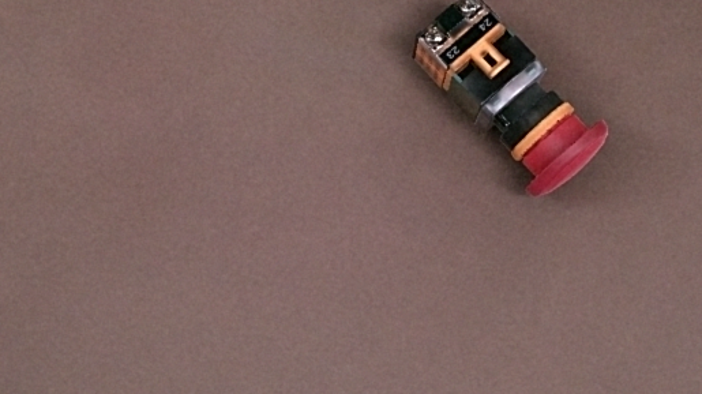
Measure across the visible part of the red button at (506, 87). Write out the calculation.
Physical size ≈ 7.6 cm
Edges: (442, 12), (577, 170)
Size in pixels = √((577 − 442)² + (170 − 12)²) = 208 px
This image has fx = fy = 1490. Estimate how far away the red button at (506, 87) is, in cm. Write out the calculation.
Depth = focal length × physical size ÷ size in pixels = 1490 × 7.6 ÷ 208 = 54.4 cm
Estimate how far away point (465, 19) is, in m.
0.55
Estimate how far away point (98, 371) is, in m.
0.56
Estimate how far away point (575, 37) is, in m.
0.59
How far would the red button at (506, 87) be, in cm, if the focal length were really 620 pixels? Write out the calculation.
Depth = focal length × physical size ÷ size in pixels = 620 × 7.6 ÷ 208 = 22.7 cm
